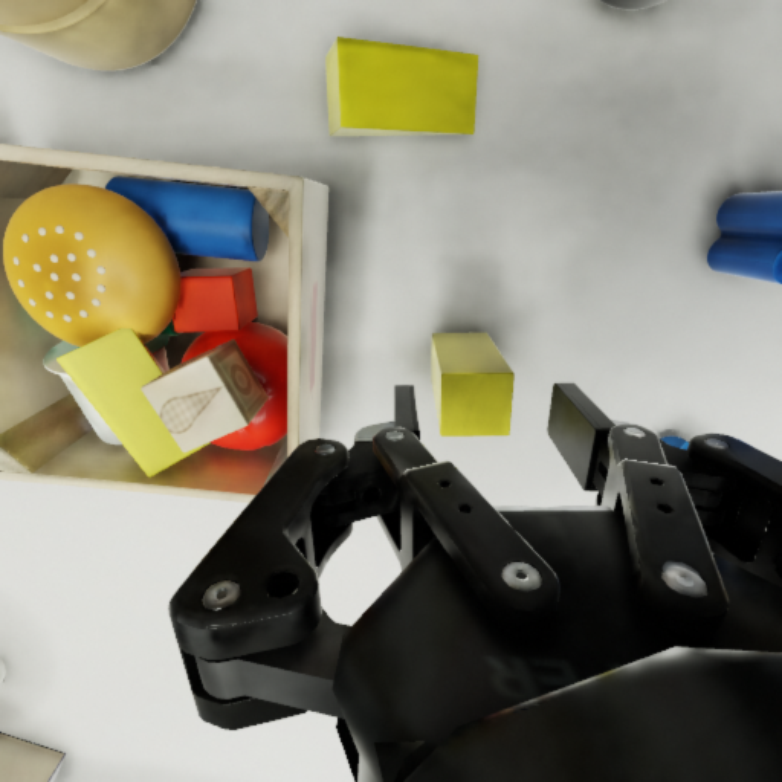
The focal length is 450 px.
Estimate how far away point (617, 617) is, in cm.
7.1
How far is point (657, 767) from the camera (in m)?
0.033
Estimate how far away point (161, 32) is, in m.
0.172
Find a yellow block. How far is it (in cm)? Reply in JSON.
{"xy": [471, 364], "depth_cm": 18.5}
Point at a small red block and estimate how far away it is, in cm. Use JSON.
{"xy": [217, 289], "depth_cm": 19.1}
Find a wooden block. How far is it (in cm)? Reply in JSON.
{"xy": [191, 416], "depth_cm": 16.8}
